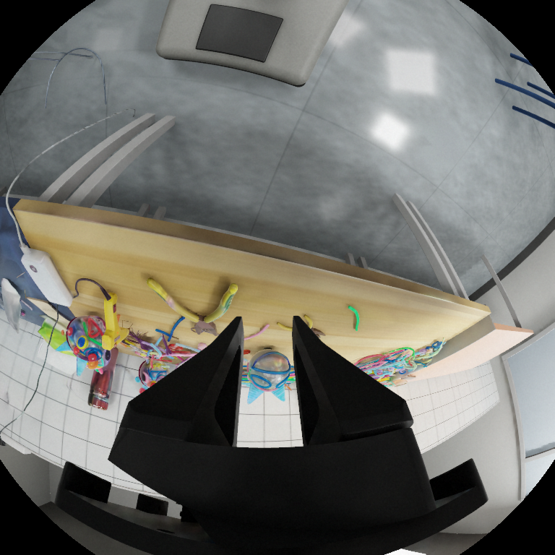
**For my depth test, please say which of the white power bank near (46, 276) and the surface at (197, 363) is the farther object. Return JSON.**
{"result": "white power bank near (46, 276)"}

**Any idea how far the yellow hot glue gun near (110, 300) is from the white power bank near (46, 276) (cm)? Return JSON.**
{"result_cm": 14}

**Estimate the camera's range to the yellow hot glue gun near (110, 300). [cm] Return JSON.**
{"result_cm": 33}

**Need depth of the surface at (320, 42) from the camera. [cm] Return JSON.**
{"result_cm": 37}

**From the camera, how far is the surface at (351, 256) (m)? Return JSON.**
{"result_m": 1.33}

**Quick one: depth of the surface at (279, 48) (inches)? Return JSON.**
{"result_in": 15}

